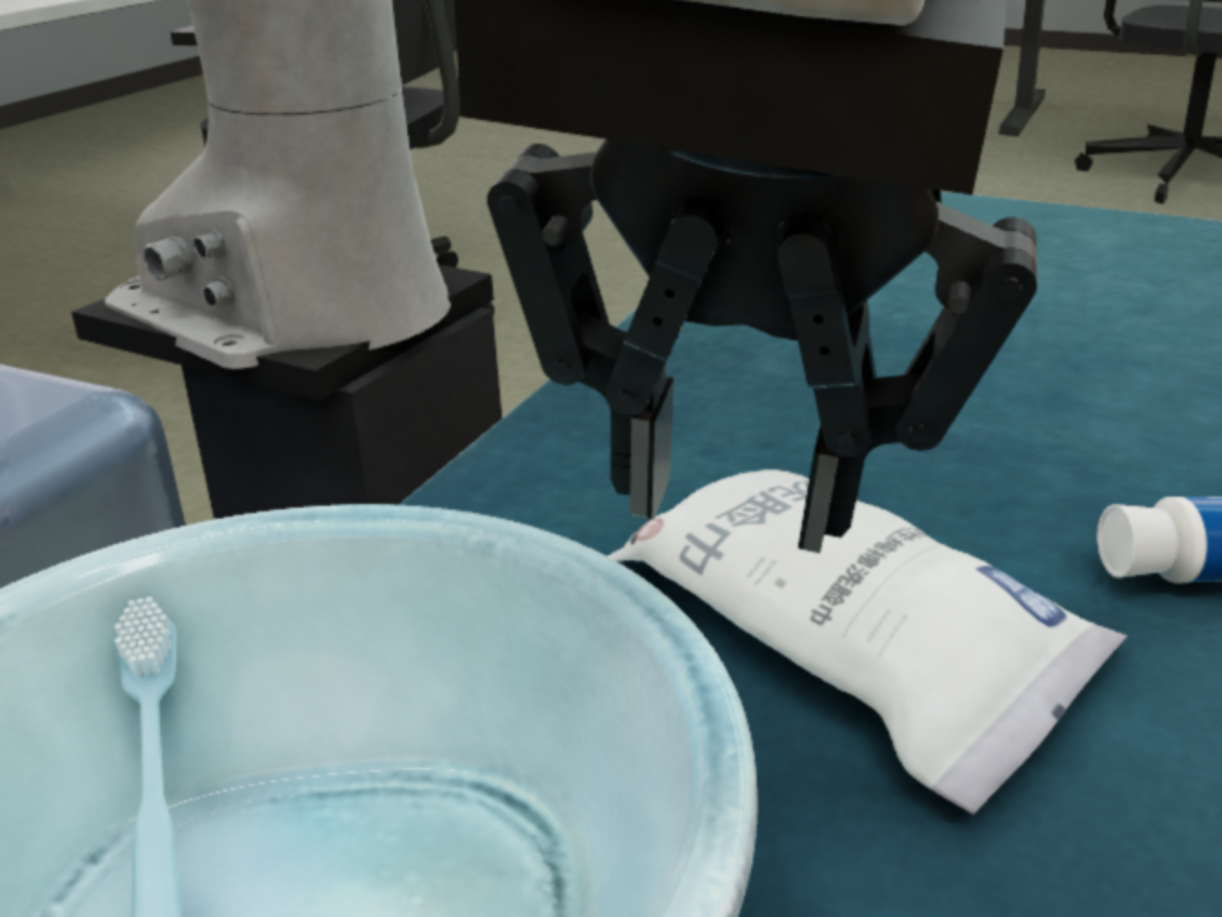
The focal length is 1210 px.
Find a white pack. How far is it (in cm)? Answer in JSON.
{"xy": [964, 726], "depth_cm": 41.8}
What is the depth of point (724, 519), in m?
0.50
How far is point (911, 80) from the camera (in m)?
0.19
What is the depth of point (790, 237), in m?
0.28
